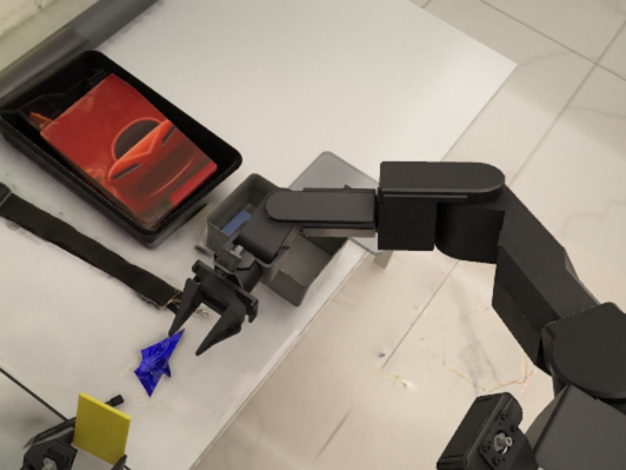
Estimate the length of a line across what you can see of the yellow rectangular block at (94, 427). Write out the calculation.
True span ≈ 6.9 cm
Edge pixels: (76, 418), (125, 442)
Span in pixels = √((125 − 76)² + (442 − 418)²) = 55 px
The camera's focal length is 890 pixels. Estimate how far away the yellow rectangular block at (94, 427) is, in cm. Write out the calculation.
Distance from the camera = focal length × true span ÷ span in pixels = 890 × 6.9 ÷ 55 = 111.7 cm
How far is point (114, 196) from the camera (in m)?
1.41
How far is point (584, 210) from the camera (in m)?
2.66
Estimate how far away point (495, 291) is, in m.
1.06
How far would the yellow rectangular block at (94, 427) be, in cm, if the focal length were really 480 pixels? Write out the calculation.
Distance from the camera = focal length × true span ÷ span in pixels = 480 × 6.9 ÷ 55 = 60.2 cm
